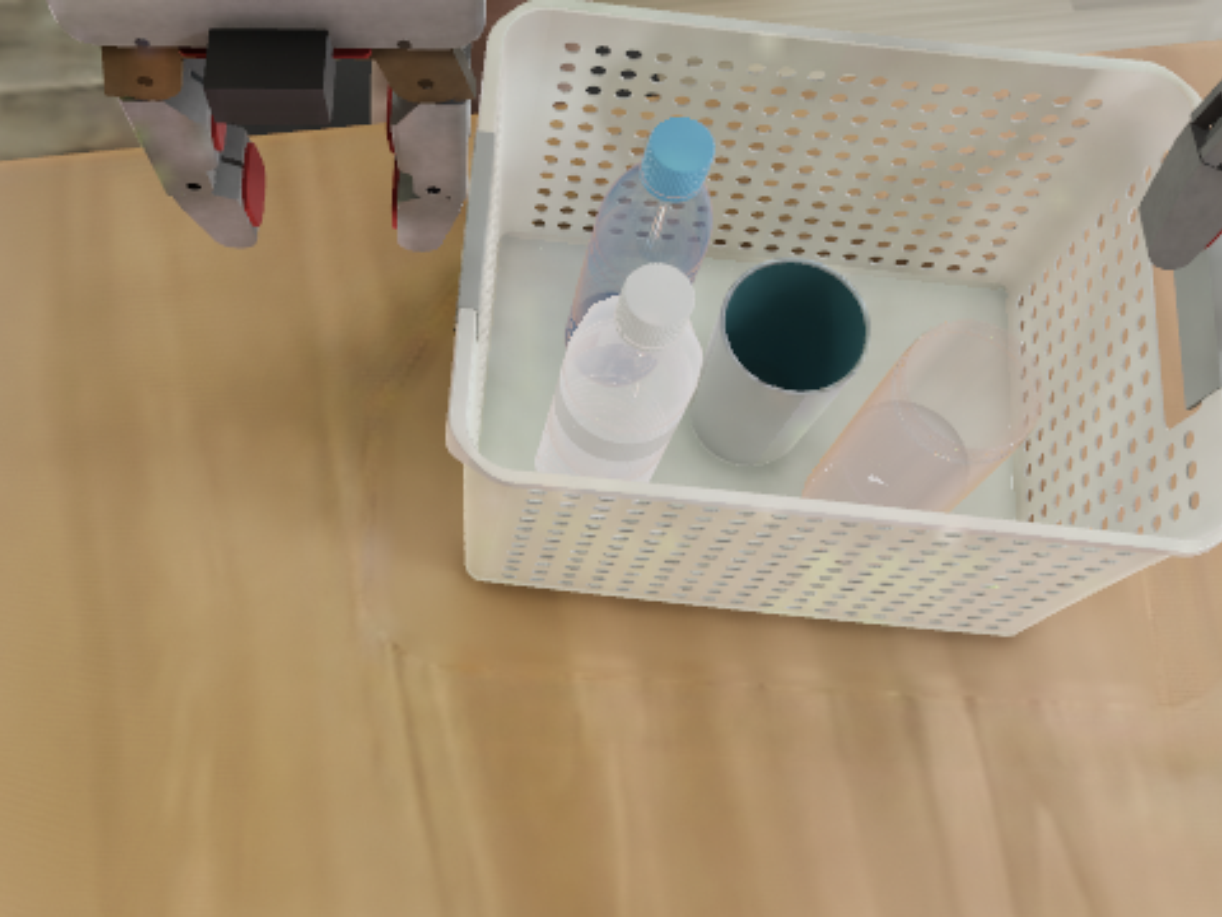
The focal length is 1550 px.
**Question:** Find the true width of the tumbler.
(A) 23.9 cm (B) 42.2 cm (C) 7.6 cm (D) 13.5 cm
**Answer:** C

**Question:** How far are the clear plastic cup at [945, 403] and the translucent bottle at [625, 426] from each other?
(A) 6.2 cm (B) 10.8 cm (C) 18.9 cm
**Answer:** C

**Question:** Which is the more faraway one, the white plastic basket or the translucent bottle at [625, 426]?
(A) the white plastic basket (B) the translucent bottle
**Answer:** A

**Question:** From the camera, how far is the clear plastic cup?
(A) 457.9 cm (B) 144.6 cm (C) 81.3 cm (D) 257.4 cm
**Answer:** C

